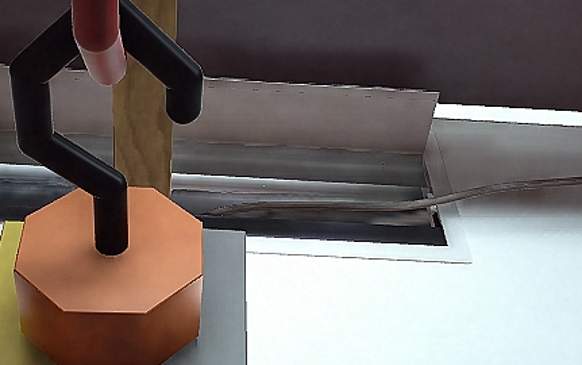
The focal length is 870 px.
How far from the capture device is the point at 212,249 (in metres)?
0.14

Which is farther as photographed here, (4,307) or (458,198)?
(458,198)

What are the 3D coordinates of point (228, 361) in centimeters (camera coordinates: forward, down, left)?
(12.1, 2.5, 0.9)

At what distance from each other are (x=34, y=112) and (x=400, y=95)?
1.690 ft

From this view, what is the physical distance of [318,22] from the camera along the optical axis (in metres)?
0.60

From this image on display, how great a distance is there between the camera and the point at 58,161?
105 millimetres

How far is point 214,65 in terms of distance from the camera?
617 mm

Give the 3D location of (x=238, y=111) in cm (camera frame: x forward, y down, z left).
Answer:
(60.3, -4.9, 3.7)

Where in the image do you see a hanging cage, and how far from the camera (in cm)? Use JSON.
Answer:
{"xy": [68, 321], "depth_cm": 10.8}

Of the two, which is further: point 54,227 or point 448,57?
point 448,57

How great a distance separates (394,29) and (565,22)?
11.7 centimetres

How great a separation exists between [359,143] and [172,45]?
0.53 m

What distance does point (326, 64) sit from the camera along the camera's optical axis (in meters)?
0.62

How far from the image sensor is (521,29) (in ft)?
2.01

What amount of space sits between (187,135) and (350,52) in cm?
13.0

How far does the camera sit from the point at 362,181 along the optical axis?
615 mm

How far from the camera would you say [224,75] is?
0.62 metres

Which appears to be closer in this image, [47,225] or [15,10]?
[47,225]
